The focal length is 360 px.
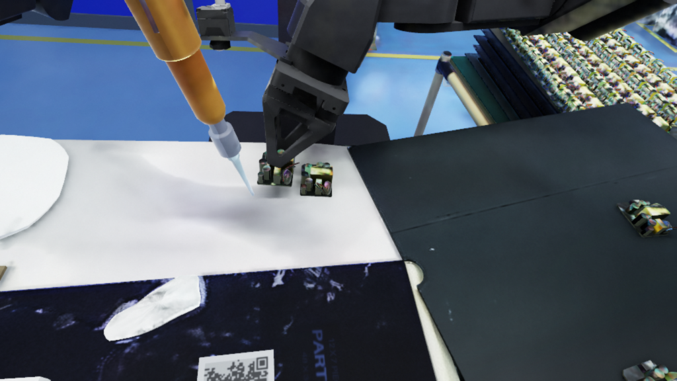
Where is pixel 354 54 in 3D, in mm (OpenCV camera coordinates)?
(12, -108, 290)

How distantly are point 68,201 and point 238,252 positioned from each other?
18.3 cm

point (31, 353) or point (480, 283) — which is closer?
point (31, 353)

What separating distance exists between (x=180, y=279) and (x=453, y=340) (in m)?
0.241

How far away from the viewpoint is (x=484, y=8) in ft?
0.988

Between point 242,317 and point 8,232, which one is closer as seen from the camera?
point 242,317

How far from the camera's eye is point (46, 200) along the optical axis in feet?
1.162

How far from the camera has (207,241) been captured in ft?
1.155

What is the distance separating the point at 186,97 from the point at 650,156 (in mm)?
601

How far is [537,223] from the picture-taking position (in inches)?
15.93

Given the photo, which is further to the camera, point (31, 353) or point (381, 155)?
point (381, 155)

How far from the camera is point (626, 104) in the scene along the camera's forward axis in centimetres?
58.9

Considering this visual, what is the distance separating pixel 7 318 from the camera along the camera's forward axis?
28.9 cm

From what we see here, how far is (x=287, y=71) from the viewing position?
0.291 meters

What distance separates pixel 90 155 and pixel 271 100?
24.5 cm

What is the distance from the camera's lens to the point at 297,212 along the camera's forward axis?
385 mm

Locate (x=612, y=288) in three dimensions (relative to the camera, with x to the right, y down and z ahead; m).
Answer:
(0.271, 0.097, 0.360)
